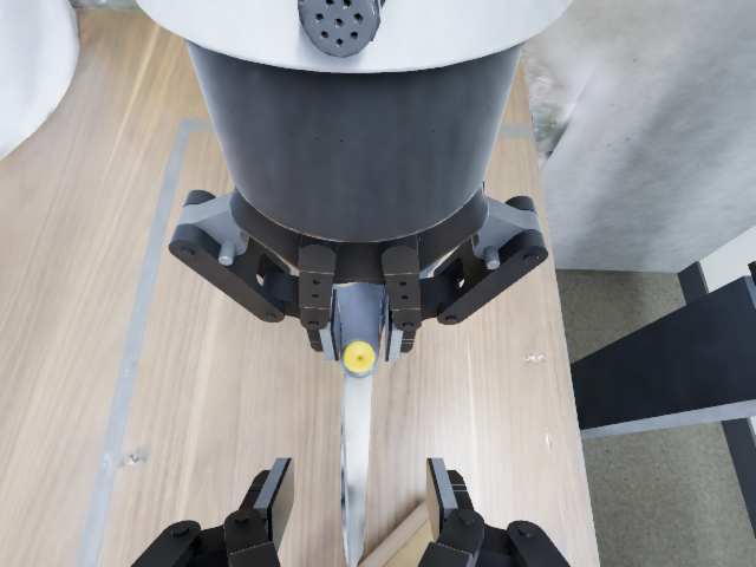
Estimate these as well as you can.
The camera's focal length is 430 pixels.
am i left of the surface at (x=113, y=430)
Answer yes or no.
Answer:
No
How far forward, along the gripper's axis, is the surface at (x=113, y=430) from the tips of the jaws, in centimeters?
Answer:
24.0
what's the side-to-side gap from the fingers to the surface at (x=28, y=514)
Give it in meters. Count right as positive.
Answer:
-0.321
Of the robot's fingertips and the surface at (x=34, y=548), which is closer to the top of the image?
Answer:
The robot's fingertips
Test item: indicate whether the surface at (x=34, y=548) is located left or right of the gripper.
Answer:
left
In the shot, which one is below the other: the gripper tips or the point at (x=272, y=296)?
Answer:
The gripper tips
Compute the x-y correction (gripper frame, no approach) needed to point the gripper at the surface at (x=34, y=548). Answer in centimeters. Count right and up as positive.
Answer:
(-30.7, -18.2)
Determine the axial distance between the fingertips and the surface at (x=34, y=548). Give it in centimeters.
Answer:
18.7
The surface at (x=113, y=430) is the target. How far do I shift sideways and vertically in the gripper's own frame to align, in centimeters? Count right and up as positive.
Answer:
(-25.9, -9.4)
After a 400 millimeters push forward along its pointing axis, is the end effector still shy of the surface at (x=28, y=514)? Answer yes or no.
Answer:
No
